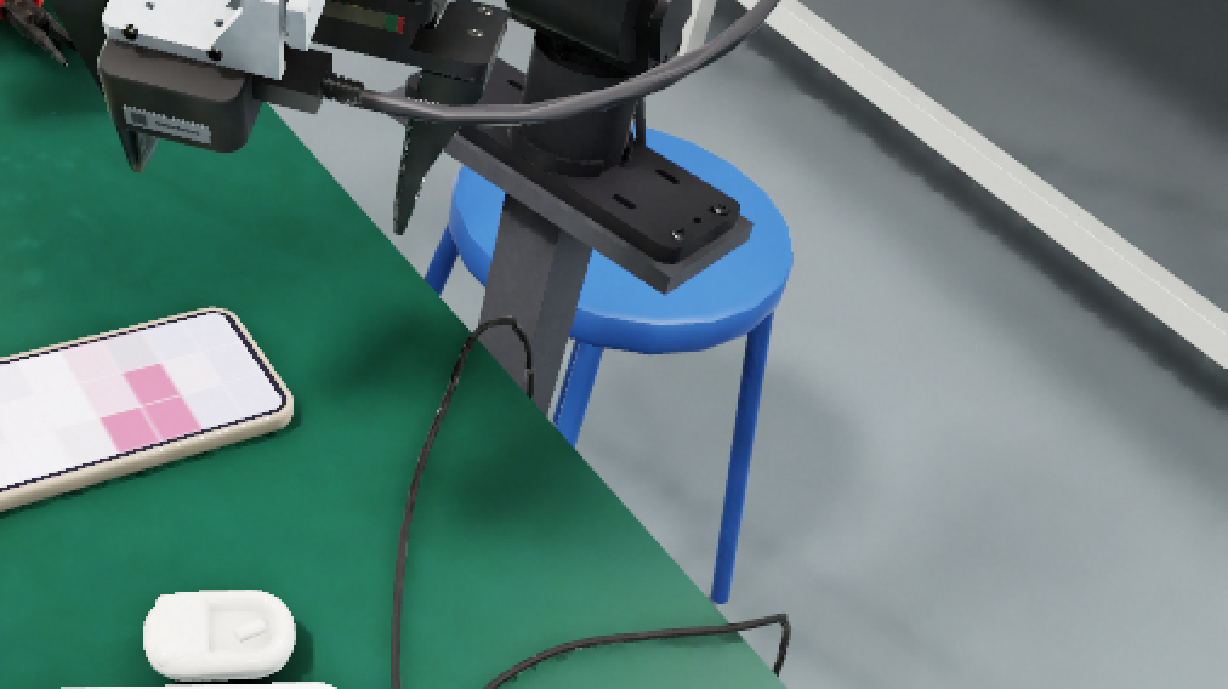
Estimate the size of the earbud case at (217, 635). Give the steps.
Physical size ≈ 5.5 cm
Edges: (143, 638), (293, 633)
Apparent size = sqrt((293 - 143)^2 + (638 - 633)^2) = 150 px
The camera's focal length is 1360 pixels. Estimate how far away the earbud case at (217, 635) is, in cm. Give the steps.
Distance from the camera = focal length * physical size / apparent size = 1360 * 5.5 / 150 = 49.9 cm
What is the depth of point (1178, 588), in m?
1.692
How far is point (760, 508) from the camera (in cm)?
168.0
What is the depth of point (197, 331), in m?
0.637
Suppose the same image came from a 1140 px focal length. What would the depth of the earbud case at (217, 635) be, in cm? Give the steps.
Distance from the camera = focal length * physical size / apparent size = 1140 * 5.5 / 150 = 41.8 cm
